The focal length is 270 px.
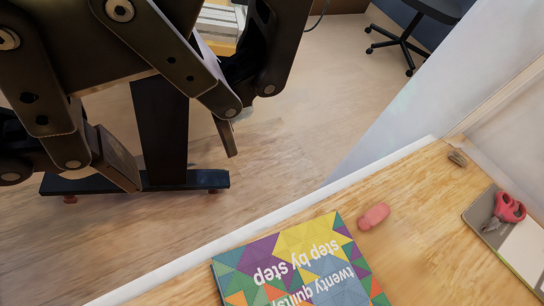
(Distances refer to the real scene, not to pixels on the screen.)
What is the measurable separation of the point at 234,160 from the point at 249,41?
3.812 feet

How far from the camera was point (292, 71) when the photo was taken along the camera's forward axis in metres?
1.798

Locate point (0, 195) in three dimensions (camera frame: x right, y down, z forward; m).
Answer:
(-0.934, 0.145, 0.924)

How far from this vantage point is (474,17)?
1.469ft

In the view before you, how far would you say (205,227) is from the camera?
104.7cm

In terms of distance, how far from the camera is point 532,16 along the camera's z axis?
1.276 ft

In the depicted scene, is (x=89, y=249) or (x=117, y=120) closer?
(x=89, y=249)

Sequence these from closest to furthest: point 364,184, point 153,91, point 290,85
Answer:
point 364,184, point 153,91, point 290,85

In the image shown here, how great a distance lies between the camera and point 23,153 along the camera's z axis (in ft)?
0.314

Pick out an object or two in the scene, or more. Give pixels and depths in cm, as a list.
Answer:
- red-handled scissors (506,212): 43.6 cm

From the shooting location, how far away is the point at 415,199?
0.424m

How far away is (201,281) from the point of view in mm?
279

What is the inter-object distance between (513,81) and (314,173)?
95.9 cm

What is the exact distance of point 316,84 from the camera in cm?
178.4

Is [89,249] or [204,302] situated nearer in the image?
[204,302]

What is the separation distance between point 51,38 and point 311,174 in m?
1.299

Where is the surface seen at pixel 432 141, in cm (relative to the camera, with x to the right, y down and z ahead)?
(32.0, -2.4, 53.7)

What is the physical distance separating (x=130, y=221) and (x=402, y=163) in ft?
3.076
